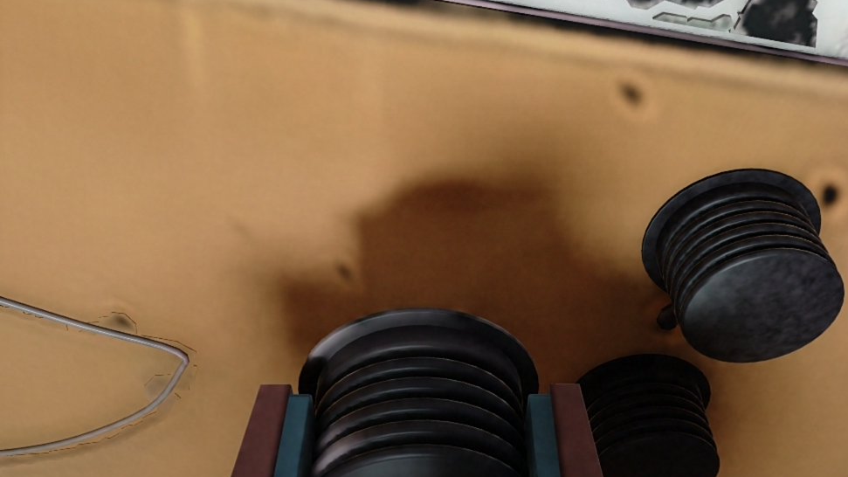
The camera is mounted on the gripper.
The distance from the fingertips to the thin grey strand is 106 mm.
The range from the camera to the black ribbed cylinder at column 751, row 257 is 142 mm.
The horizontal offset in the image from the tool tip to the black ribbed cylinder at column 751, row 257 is 61 mm to the right.
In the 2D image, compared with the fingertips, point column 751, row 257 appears higher.
